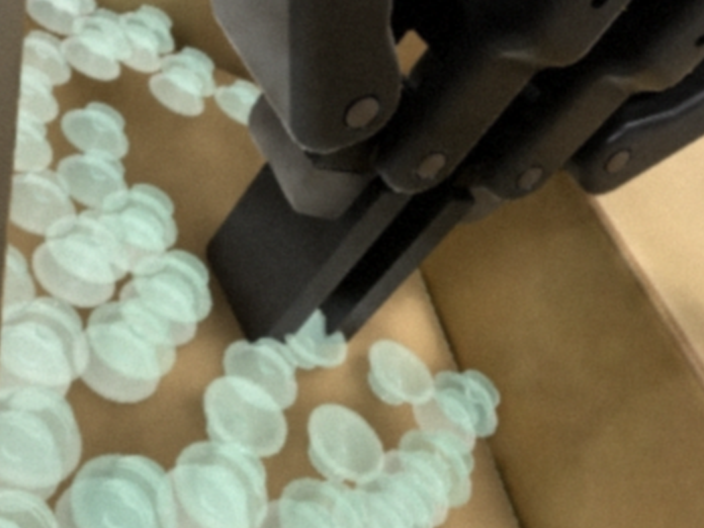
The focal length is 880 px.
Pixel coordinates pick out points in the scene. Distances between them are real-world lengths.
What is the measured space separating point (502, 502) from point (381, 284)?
44 millimetres

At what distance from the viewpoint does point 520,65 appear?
4.34 inches

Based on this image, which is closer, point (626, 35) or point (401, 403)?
point (626, 35)

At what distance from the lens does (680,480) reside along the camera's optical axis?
0.137 metres

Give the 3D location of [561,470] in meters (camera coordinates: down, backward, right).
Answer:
(0.034, -0.153, 0.034)

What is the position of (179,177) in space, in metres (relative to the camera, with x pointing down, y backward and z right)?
(-0.017, -0.168, -0.034)

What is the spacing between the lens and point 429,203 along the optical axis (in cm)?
13.9

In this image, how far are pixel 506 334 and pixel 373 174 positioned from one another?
0.060 metres

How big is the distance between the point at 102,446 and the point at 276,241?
43mm

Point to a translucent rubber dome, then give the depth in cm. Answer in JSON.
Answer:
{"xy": [405, 494], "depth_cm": 12.6}

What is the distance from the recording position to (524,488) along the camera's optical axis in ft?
0.515

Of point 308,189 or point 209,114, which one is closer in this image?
point 308,189

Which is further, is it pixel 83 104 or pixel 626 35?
pixel 83 104

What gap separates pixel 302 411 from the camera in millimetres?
142

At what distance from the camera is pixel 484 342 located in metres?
0.176

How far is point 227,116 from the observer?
0.645ft

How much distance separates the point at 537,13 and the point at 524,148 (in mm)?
31

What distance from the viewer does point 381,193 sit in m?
0.125
